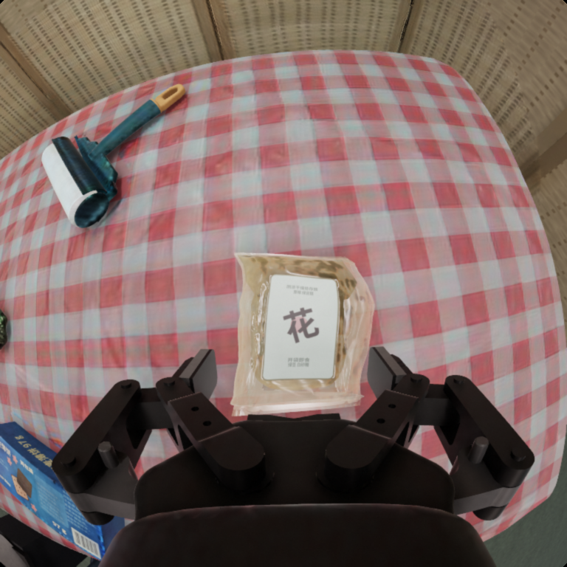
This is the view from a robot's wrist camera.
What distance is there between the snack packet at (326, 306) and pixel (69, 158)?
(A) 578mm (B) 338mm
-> B
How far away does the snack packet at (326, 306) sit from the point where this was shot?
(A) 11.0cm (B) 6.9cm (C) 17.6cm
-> C
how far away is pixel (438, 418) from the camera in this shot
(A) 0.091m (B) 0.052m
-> A
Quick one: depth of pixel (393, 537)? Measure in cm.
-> 1.9cm
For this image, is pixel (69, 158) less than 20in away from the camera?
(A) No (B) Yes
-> B
